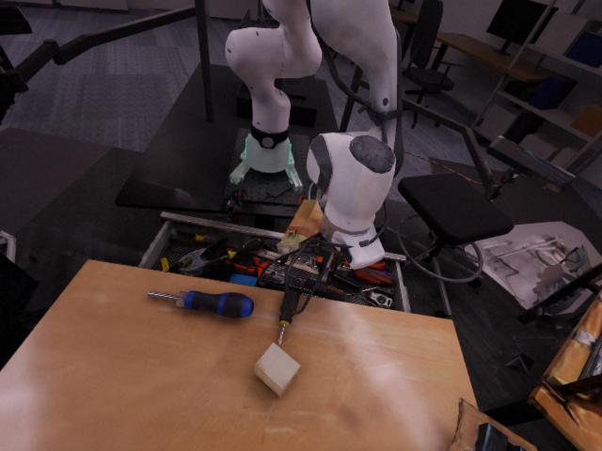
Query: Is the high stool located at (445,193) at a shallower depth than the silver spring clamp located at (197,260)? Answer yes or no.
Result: no
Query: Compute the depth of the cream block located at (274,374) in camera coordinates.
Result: 39.1 cm
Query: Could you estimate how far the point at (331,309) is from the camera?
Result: 52.0 cm
